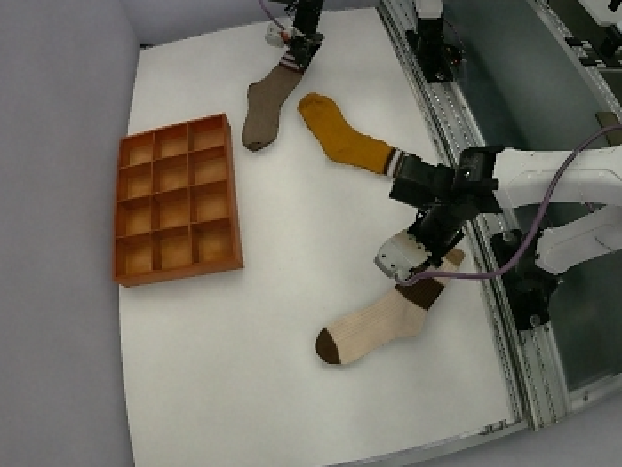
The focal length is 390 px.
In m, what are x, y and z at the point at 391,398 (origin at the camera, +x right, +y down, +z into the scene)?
(0.139, 0.291, 0.641)

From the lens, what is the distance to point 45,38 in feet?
1.82

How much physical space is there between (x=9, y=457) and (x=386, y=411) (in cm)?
59.0

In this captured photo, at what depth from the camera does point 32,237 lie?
0.51 metres

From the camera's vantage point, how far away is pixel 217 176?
2.679 feet

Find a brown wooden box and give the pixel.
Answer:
(198, 231)

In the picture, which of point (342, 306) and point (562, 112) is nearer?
point (342, 306)

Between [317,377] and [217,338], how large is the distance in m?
0.20

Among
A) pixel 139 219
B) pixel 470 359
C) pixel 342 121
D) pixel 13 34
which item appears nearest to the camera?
pixel 13 34

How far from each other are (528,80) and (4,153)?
1.16 metres

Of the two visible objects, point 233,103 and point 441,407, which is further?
point 233,103

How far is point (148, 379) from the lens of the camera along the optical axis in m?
0.68

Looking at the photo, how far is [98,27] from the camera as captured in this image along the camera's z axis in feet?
2.55

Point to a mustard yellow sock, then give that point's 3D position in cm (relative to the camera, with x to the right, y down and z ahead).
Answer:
(340, 144), at (6.2, -19.0, 82.9)

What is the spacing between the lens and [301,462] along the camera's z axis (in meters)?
0.61

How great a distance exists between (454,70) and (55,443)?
113.8 centimetres

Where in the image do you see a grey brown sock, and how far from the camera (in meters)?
[256,135], 0.842 meters

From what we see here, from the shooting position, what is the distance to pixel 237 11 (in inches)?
40.63

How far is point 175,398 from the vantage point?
66.3 centimetres

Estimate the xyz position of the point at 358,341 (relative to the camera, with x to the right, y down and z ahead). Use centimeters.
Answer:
(8.2, 19.2, 67.6)
